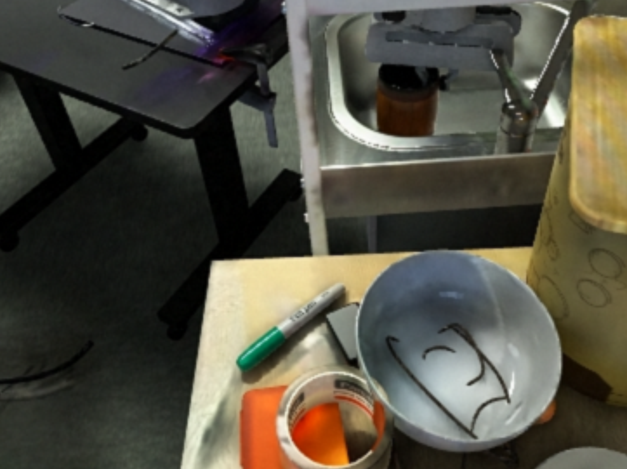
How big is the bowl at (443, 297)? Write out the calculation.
Actual span ≈ 18.3 cm
Edge pixels: (411, 255), (504, 442)
Apparent span = sqrt((504 - 411)^2 + (442 - 255)^2) = 209 px
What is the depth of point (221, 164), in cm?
156.0
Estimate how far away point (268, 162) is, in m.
2.195
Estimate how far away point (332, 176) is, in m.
0.760
